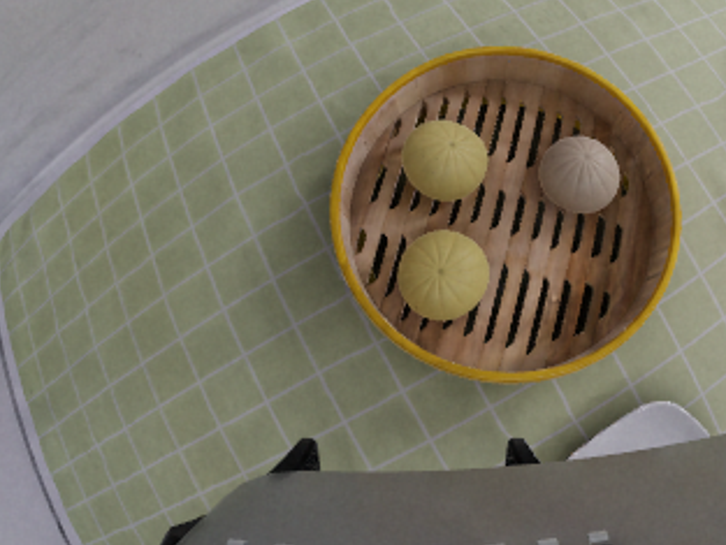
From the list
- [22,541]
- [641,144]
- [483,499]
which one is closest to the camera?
[483,499]

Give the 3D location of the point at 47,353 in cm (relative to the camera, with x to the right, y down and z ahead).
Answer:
(-32.4, 7.8, 38.4)

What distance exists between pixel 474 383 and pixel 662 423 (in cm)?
13.6

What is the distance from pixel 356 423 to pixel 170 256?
0.676ft

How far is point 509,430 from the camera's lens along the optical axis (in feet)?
0.942

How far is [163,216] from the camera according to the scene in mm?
375

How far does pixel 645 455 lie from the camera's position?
0.106 feet

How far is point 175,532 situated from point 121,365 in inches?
12.47

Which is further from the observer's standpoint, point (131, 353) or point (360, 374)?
point (131, 353)

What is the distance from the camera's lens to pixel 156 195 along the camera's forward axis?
0.381 meters

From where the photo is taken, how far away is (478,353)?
27.5 centimetres

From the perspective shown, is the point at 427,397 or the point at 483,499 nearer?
the point at 483,499

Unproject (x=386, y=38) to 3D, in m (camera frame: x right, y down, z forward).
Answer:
(0.014, -0.204, 0.362)

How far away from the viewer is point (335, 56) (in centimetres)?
36.8

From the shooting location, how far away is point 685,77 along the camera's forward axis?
0.301 meters

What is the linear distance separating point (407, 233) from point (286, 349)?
0.123 meters

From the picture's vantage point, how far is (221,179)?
1.202 feet

